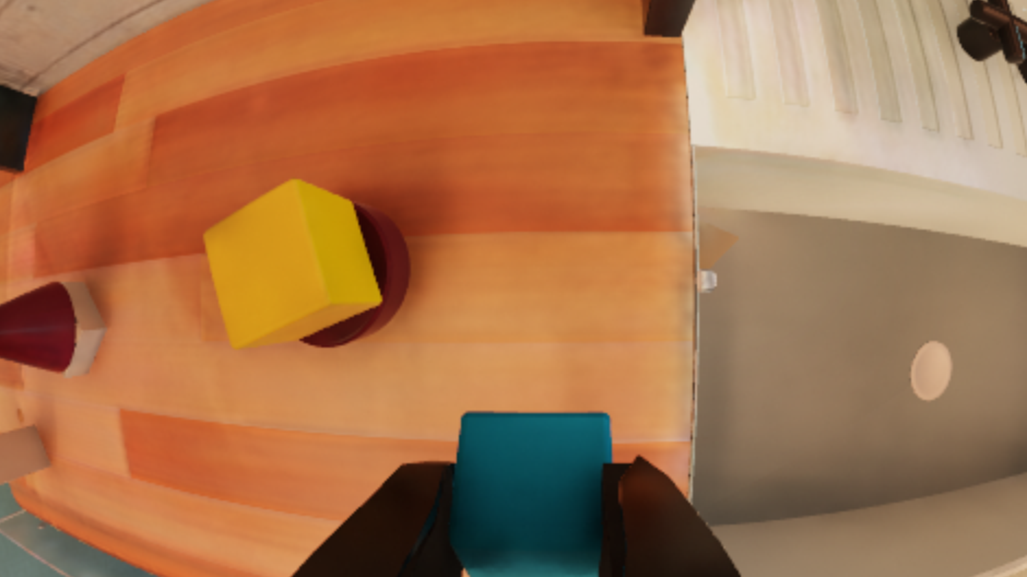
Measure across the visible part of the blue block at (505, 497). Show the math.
Actual size ≈ 2.6 cm
Edge pixels: (452, 496), (600, 501)
Apparent size = √((600 - 452)² + (501 - 496)²) = 148 px
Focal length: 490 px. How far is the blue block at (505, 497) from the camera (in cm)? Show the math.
Distance = focal length × actual size / apparent size = 490 × 2.6 / 148 = 8.6 cm
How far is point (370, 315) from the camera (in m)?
0.119
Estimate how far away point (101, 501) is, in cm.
14.5
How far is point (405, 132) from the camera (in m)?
0.132
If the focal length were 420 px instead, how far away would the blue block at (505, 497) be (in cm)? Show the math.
Distance = focal length × actual size / apparent size = 420 × 2.6 / 148 = 7.4 cm
